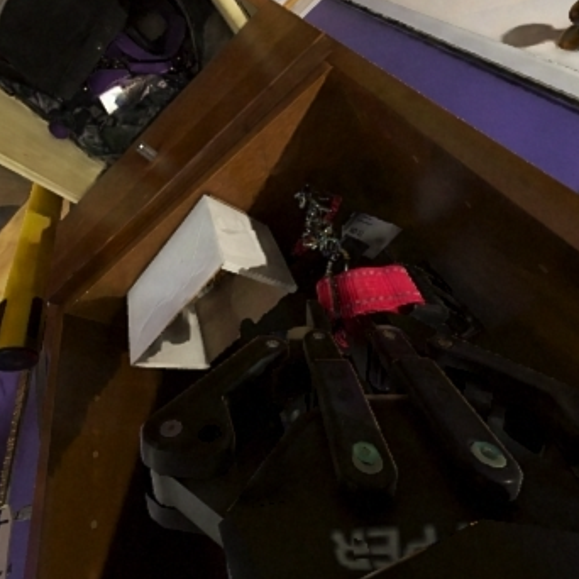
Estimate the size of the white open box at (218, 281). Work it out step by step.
Real size ≈ 17.1 cm
Edge pixels: (152, 367), (264, 223)
Apparent size = √((264 − 152)² + (367 − 223)²) = 182 px
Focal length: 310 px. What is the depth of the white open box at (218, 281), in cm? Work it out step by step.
Depth = focal length × real size ÷ apparent size = 310 × 17.1 ÷ 182 = 29.1 cm
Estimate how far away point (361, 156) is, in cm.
29.8
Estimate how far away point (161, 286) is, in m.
0.28
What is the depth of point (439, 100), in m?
0.64
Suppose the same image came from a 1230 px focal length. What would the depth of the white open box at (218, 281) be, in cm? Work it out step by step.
Depth = focal length × real size ÷ apparent size = 1230 × 17.1 ÷ 182 = 115.6 cm
